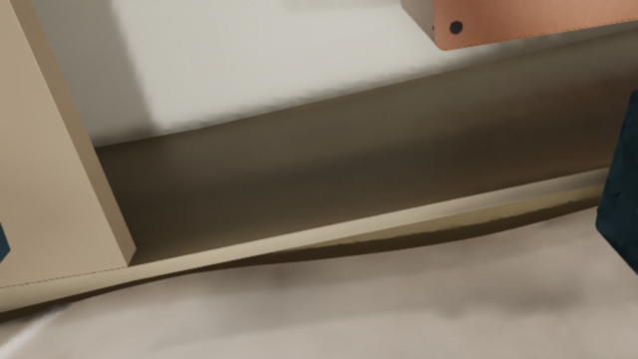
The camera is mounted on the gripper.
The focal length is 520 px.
Can you tell how far the surface at (71, 167) is from the camera?
Options: 445 millimetres | 155 millimetres | 313 millimetres | 220 millimetres
-> 445 millimetres
Can you tell how far the surface at (195, 185) is from the camera?
Options: 628 millimetres | 1184 millimetres | 333 millimetres
-> 628 millimetres
Can you tell how far the surface at (467, 96) is from the camera?
Options: 675 millimetres | 337 millimetres | 168 millimetres | 84 millimetres
-> 675 millimetres
Can you tell how far the surface at (467, 188) is from the camera?
Options: 477 millimetres | 283 millimetres
-> 477 millimetres
Can you tell how far the surface at (578, 171) is from the camera?
Options: 235 millimetres | 461 millimetres
-> 461 millimetres
Can you tell how far the surface at (333, 153) is from the camera?
Options: 966 millimetres | 619 millimetres
-> 619 millimetres
